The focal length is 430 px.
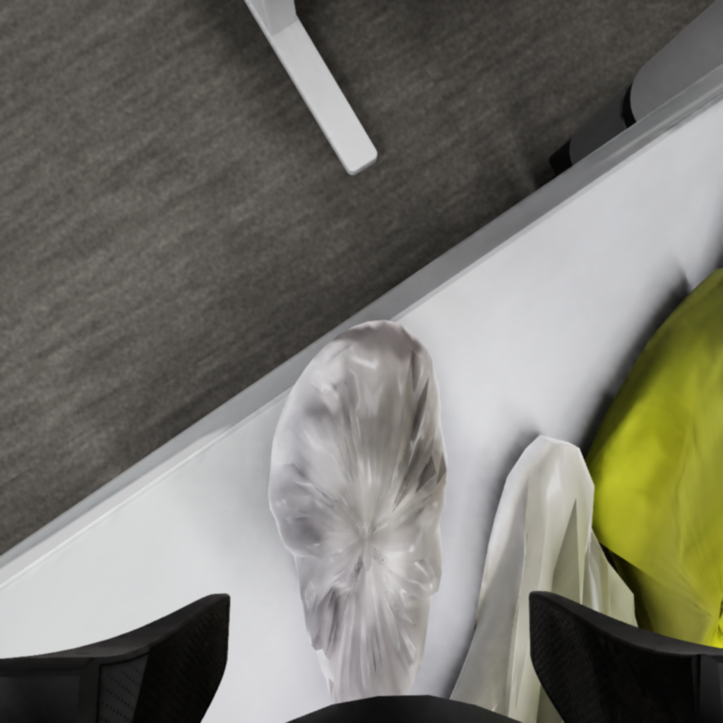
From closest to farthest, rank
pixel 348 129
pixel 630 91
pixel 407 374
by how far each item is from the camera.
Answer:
pixel 407 374, pixel 630 91, pixel 348 129

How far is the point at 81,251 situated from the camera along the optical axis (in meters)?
0.766

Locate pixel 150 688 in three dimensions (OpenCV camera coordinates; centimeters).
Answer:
(-4.3, 6.7, 8.8)

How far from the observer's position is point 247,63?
29.65 inches

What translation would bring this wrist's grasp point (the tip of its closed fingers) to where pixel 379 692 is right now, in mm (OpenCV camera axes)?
(3, 66, 61)

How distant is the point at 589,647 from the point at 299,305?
2.373ft

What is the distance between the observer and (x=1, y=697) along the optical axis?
6.6 cm

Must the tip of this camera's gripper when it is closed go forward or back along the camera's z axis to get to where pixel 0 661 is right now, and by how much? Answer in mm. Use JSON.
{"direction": "back", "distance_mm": 64}

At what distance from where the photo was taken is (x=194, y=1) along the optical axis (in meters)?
0.743

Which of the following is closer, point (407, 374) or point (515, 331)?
point (407, 374)

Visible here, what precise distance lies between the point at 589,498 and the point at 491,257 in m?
0.129

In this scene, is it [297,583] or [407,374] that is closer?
[407,374]

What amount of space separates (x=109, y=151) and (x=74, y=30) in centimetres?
20.8

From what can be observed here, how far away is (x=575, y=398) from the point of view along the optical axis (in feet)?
0.786

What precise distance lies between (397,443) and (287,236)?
2.166 ft

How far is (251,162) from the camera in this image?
2.509ft

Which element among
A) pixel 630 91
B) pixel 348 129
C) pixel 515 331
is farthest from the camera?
pixel 348 129

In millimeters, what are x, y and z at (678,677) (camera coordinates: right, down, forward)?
(54, 54, 74)

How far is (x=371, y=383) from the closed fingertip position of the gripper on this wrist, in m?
0.095

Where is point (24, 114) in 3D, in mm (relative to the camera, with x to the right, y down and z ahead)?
(-584, -428, 747)

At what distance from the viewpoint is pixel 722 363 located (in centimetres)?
19.9

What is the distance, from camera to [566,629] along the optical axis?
112mm

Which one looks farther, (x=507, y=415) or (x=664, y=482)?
(x=507, y=415)

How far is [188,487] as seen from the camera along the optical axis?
23.6 cm

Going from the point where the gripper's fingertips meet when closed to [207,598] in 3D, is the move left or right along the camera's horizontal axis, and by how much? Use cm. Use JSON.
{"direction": "left", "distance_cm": 5.0}

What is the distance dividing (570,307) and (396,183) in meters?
0.615

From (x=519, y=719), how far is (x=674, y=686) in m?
0.161
